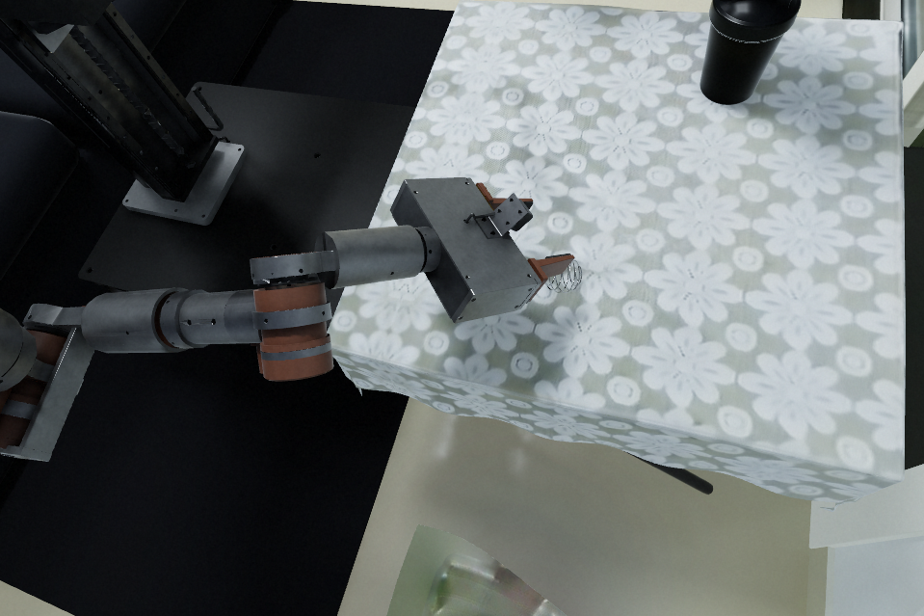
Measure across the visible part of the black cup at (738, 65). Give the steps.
Actual span ≈ 7.0 cm
Endpoints: (704, 60), (764, 70)
Apparent span = √((764 - 704)² + (70 - 60)²) = 61 px
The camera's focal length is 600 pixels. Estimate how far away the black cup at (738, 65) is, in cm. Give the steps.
Distance = focal length × actual span / apparent span = 600 × 7.0 / 61 = 68.9 cm
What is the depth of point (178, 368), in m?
1.37
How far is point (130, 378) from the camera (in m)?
1.38
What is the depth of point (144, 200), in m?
1.10
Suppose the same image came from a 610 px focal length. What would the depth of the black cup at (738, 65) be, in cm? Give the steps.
Distance = focal length × actual span / apparent span = 610 × 7.0 / 61 = 70.0 cm
